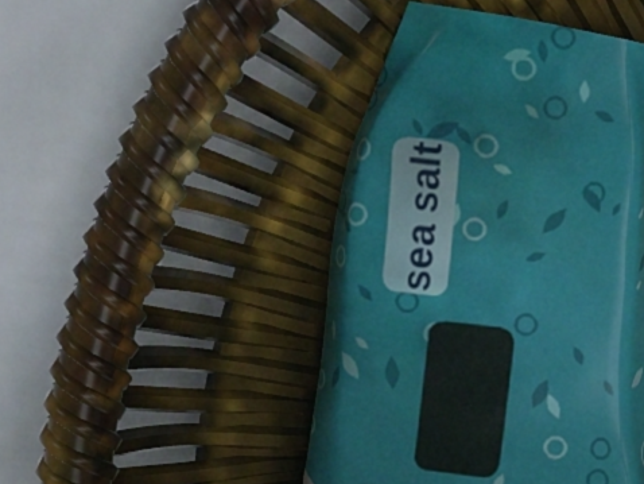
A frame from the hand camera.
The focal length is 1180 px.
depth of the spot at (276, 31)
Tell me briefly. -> Along the camera's viewing axis, the spot at (276, 31) is 20.6 centimetres out.
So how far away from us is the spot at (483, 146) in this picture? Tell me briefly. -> Relative to the camera, the spot at (483, 146) sits at a depth of 16.7 centimetres.
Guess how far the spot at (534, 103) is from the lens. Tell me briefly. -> Measured from the camera, the spot at (534, 103) is 16.6 centimetres away.
